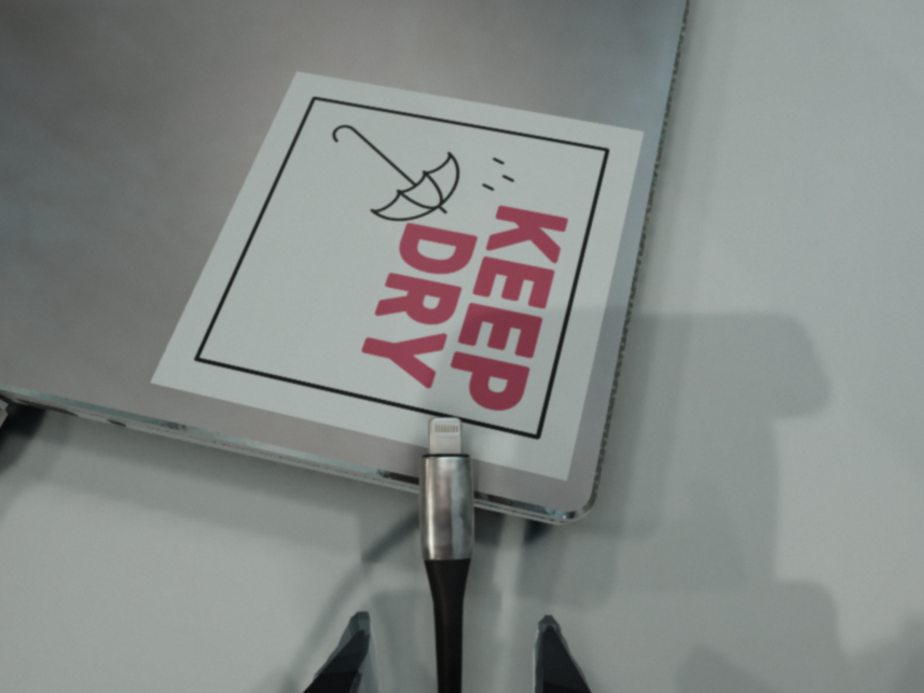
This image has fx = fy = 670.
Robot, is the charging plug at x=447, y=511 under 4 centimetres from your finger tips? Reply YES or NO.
YES.
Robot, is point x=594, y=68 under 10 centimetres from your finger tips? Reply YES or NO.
NO.
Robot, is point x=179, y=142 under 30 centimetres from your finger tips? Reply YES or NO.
YES.
